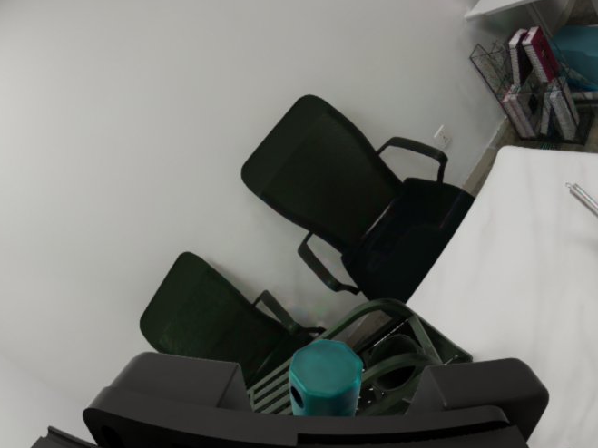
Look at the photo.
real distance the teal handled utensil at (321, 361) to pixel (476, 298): 535 millimeters
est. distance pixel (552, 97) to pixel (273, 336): 1711 millimeters
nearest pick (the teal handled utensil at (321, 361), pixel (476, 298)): The teal handled utensil at (321, 361)
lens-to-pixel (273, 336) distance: 1325 millimeters
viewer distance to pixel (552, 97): 1082 millimeters
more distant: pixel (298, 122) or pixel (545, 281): Pixel (298, 122)
